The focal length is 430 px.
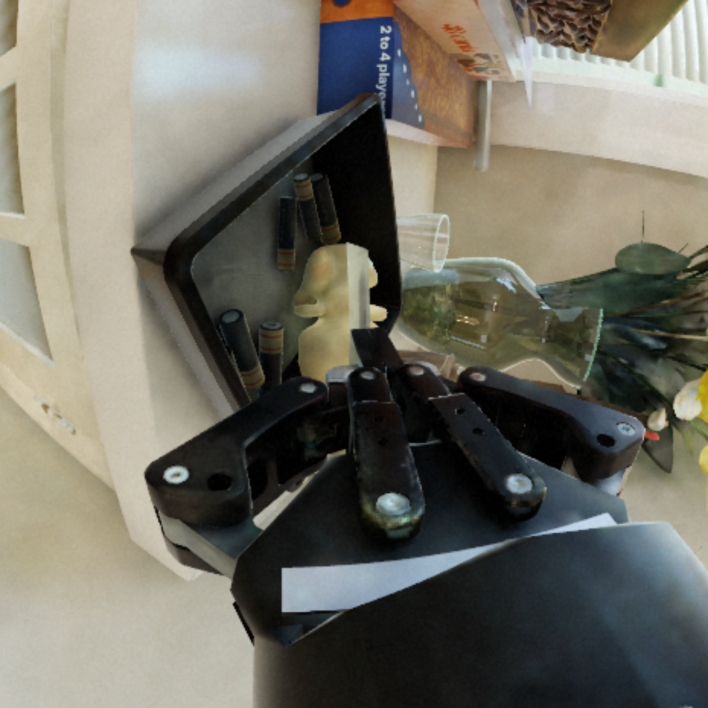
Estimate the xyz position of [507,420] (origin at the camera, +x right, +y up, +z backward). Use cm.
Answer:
(4.8, -2.2, -12.8)

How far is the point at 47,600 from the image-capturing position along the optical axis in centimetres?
21.1

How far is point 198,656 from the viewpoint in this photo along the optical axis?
0.21 m

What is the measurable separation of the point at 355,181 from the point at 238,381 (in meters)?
0.16

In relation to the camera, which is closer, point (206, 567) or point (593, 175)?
point (206, 567)

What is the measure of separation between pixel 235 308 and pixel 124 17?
0.509 ft

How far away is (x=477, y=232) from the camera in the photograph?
0.53 meters

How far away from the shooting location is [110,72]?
0.428 ft

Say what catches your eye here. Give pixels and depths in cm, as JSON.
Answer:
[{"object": "battery", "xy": [238, 332], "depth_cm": 21.2}]

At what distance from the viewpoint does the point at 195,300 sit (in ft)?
0.43

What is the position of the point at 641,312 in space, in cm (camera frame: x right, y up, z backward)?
(32.8, 3.3, -41.8)

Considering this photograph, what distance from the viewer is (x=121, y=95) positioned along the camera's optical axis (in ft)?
0.43

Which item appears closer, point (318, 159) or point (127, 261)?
point (127, 261)

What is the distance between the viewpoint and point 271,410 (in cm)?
10.9

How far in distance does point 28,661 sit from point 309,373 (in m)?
0.27

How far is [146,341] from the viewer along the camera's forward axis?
18.0 cm

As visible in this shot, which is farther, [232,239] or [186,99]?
[232,239]

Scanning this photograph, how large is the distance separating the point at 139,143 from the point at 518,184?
46.7 cm
